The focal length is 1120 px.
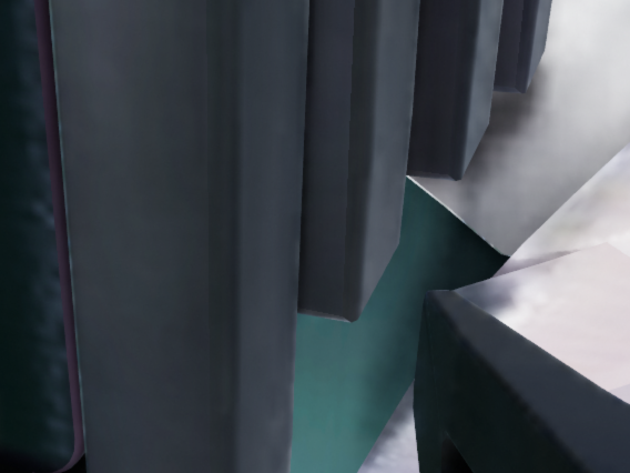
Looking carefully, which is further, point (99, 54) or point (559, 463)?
point (99, 54)

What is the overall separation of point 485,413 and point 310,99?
52 millimetres

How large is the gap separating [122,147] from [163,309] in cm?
1.8

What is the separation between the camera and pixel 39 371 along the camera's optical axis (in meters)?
0.128

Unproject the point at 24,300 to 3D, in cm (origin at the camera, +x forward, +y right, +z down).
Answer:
(12.3, -3.2, 0.7)

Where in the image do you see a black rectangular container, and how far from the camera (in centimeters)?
(162, 92), 10.1 centimeters

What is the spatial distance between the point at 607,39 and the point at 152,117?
4.27 inches

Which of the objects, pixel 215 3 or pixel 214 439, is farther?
pixel 214 439

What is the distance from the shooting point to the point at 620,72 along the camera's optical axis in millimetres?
190

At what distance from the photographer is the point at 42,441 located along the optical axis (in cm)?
13.3

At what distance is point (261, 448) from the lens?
13.1cm

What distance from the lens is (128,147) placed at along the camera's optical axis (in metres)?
0.105

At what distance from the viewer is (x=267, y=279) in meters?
0.121

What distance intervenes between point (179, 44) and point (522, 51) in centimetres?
8.2

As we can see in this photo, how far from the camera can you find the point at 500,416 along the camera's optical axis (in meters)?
0.079

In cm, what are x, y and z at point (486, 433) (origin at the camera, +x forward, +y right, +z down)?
(8.3, 1.2, 1.4)

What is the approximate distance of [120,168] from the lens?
0.106m

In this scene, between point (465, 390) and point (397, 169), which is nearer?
point (465, 390)
